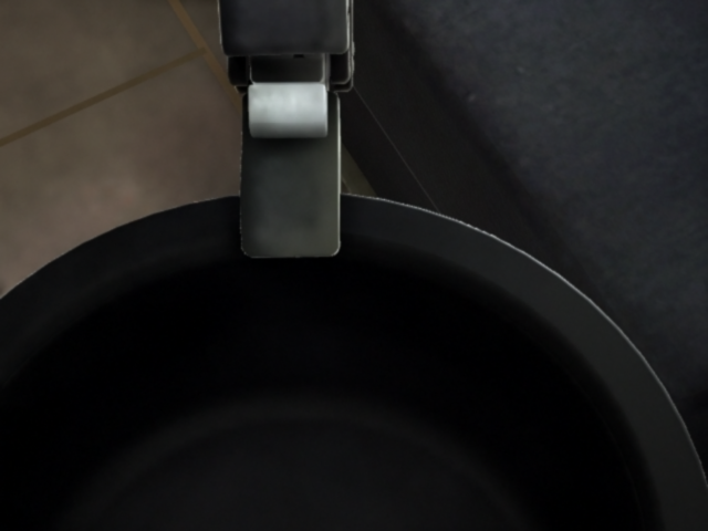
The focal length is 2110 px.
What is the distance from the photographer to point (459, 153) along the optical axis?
122.3cm

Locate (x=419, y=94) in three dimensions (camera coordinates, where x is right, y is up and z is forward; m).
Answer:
(0.039, 0.101, 1.240)

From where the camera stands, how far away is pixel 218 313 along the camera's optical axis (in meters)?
0.493

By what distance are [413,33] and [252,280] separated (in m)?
0.753

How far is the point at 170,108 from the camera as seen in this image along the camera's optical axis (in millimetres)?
1720

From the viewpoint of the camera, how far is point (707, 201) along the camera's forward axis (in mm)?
1160

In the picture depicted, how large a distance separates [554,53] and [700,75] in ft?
0.276

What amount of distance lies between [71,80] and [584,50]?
0.640 meters

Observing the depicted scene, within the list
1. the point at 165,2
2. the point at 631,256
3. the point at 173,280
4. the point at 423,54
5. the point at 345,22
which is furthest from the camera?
the point at 165,2

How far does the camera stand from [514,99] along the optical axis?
1193mm

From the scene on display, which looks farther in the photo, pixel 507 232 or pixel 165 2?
pixel 165 2

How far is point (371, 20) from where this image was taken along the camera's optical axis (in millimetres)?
1259

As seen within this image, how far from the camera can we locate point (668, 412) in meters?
0.451

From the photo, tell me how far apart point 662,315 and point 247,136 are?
0.684m

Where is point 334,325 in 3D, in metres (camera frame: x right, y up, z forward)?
(-0.005, -0.014, 0.498)

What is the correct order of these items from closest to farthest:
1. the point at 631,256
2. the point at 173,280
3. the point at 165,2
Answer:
the point at 173,280 < the point at 631,256 < the point at 165,2

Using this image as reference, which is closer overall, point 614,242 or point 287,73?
point 287,73

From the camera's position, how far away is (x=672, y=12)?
48.15 inches

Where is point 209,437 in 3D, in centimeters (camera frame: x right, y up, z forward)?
(-3.5, -4.2, 51.1)

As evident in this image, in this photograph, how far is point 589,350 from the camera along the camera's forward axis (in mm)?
458

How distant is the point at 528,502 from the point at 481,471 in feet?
0.046

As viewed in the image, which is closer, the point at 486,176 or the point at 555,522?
the point at 555,522

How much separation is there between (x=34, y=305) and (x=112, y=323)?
0.066 ft
